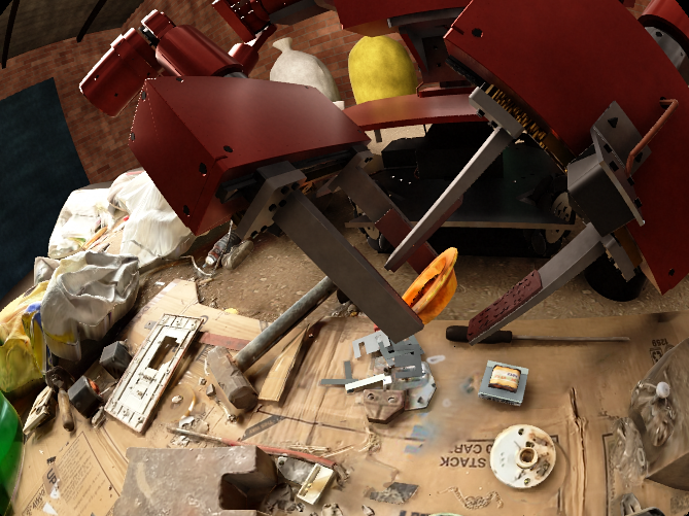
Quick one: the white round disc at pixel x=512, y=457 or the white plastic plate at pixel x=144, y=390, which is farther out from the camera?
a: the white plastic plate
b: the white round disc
a
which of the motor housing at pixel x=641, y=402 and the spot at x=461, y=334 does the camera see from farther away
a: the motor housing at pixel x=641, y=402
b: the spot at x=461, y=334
b
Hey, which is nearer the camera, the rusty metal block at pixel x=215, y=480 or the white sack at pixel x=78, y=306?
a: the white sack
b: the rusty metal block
b
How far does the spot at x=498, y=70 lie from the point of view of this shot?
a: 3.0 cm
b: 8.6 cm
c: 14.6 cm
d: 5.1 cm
b
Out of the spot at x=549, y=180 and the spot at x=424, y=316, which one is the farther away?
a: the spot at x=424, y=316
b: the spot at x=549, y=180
b
